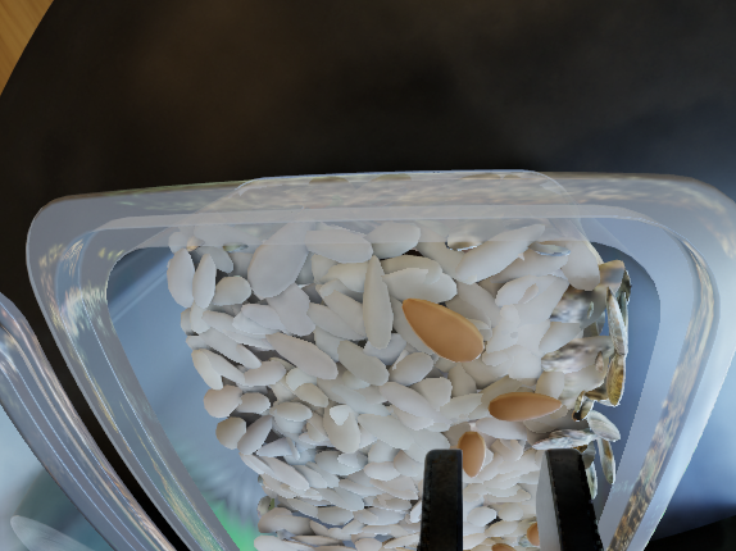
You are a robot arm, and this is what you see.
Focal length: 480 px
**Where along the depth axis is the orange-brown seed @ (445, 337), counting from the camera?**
8.7 cm

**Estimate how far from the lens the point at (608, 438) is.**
9.0 cm

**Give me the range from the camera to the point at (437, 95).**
11.6 cm

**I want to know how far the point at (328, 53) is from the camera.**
11.5 cm

